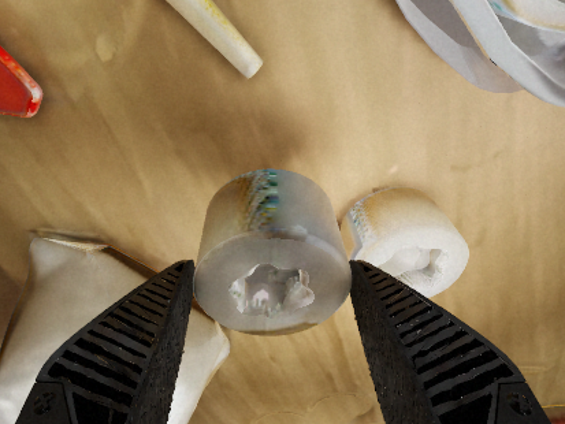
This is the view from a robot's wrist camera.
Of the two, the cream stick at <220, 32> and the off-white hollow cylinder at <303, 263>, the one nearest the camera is the off-white hollow cylinder.
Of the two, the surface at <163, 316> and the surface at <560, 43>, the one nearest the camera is the surface at <163, 316>.
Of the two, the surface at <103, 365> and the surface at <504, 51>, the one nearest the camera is the surface at <103, 365>.
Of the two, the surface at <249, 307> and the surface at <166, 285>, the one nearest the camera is the surface at <166, 285>.
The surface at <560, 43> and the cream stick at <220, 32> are 13.9cm apart.
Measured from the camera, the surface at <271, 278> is 13.3cm away.
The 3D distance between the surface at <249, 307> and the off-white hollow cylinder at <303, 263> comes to 3.1cm.
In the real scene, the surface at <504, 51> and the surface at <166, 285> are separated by 12.7cm, point to point.
